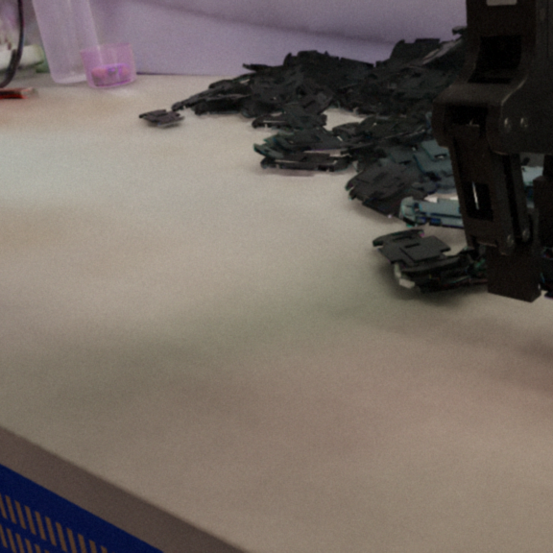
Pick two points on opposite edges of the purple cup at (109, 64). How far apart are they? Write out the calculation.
Physical span ≈ 6.5 cm
Edge pixels: (83, 69), (134, 61)
Apparent span = √((134 - 83)² + (69 - 61)²) = 52 px
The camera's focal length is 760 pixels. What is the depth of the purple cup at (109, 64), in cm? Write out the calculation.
Distance = focal length · physical span / apparent span = 760 · 6.5 / 52 = 95.0 cm
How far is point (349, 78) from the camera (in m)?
0.756
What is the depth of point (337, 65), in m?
0.780
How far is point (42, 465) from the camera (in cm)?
28.5
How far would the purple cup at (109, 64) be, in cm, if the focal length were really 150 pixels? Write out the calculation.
Distance = focal length · physical span / apparent span = 150 · 6.5 / 52 = 18.8 cm
